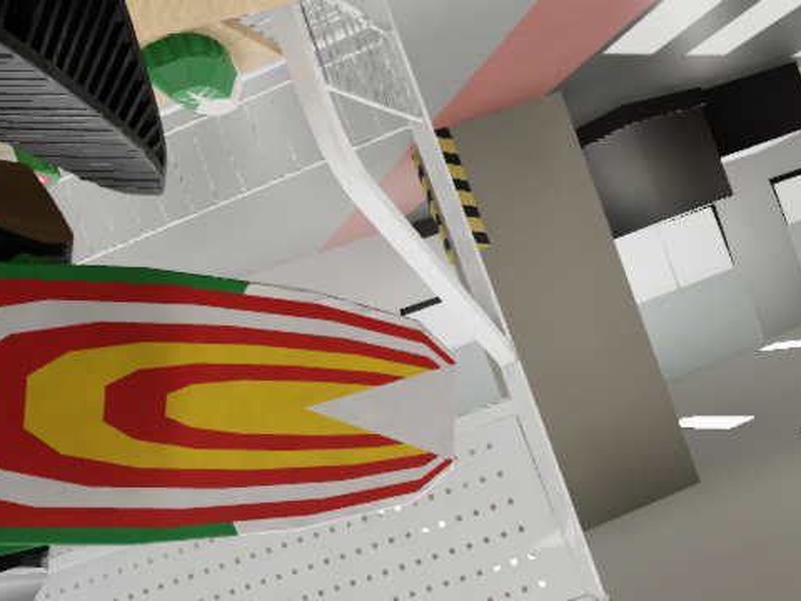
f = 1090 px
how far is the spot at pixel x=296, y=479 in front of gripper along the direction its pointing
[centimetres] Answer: 1.1 cm
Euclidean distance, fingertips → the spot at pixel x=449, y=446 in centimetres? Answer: 5.6 cm
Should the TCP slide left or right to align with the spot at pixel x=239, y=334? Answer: right
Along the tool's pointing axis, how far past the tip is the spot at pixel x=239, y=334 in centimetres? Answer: 0.7 cm
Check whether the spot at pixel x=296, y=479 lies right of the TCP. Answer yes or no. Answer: yes
